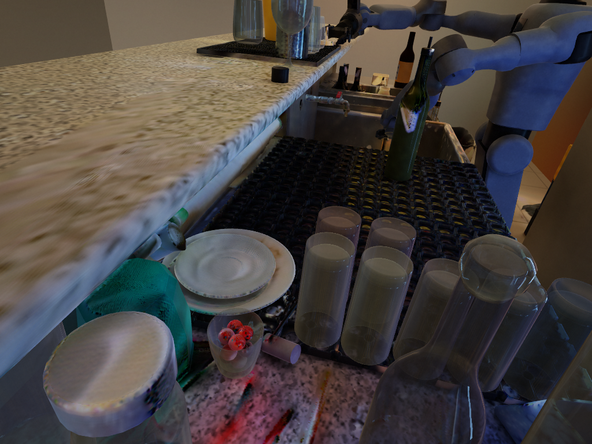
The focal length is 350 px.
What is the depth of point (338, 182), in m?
0.894
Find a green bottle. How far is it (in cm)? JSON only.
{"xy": [412, 98], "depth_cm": 81.5}
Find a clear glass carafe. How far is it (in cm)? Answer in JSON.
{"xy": [435, 372], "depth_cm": 26.7}
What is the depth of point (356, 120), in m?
1.705
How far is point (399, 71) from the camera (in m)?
1.897
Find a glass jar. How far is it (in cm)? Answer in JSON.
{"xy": [132, 383], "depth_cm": 21.2}
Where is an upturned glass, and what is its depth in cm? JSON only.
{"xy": [332, 251], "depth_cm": 40.2}
